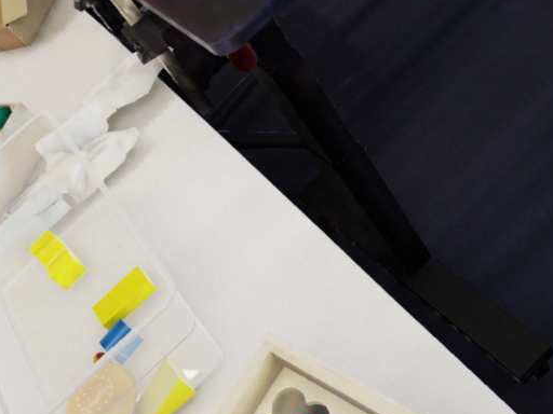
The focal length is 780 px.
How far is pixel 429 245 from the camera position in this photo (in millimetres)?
1540

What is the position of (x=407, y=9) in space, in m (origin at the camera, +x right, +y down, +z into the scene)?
(0.325, -0.492, 1.943)

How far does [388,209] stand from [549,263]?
0.338 m

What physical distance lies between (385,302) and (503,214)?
94.4 centimetres

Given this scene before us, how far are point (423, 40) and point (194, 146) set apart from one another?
45.55 inches

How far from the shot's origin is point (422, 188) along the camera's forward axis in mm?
1622

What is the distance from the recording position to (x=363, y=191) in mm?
1230

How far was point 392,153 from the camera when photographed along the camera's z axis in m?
1.708

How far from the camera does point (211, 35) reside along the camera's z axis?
672 mm

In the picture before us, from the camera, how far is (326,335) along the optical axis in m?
0.635

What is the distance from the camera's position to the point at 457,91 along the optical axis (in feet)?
5.659

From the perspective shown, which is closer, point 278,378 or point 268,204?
point 278,378

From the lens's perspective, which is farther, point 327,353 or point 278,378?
point 327,353

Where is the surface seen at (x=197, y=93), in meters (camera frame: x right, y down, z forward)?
(-0.094, -0.134, 0.914)

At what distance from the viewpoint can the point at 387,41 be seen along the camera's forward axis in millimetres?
1911

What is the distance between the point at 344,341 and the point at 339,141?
1.849 ft
